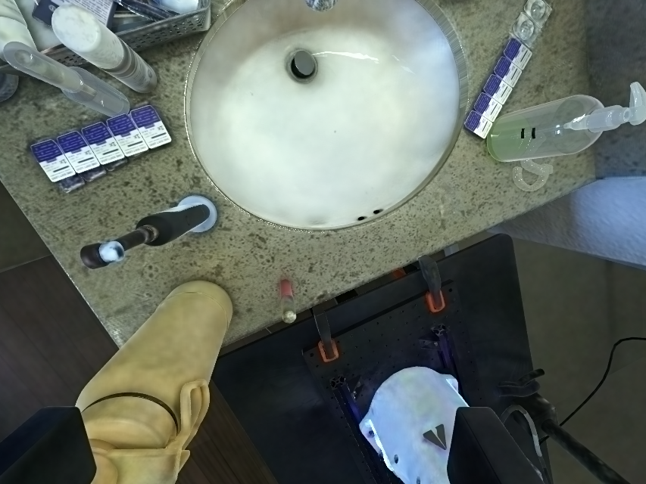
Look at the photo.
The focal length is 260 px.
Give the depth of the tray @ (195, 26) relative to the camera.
The z-distance from the camera to the tray @ (195, 26) is 12.3 inches.
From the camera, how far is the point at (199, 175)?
The scene depth at the point at (199, 175) is 14.5 inches.
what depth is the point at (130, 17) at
Relative to the camera, the point at (130, 17) sits at a depth of 12.5 inches.
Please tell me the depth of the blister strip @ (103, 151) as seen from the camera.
The camera is separated from the blister strip @ (103, 151) by 13.1 inches.
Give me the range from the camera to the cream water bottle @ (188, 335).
The camera is separated from the cream water bottle @ (188, 335) by 10.7 inches.
